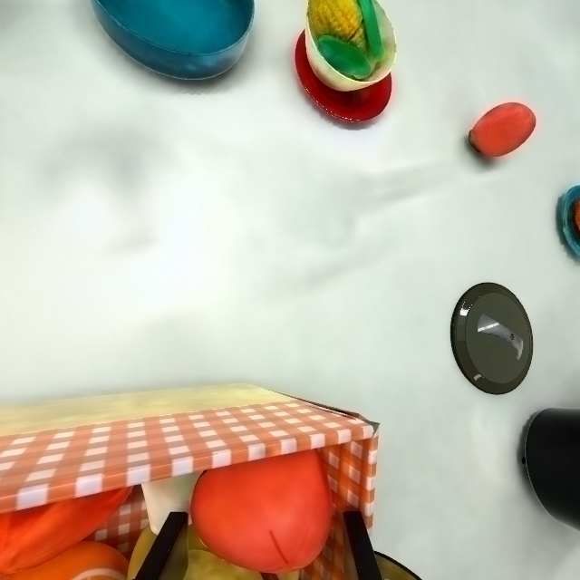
Between the teal plate located at (572, 199) and the spot at (483, 530), the more distant from the lens is the teal plate located at (572, 199).
The distance from the camera to the red fruit located at (518, 122) is 291 mm.
The z-distance from the camera to the round pot lid located at (480, 346) is 294 mm.
A string stretched from the toy corn located at (331, 23) to the red fruit located at (518, 122) would measure 199 mm.
Of the two, the spot at (468, 273) and the toy corn located at (331, 23), the one nearest the camera is the toy corn located at (331, 23).
The distance between the lens and the spot at (554, 149) is 394 mm.
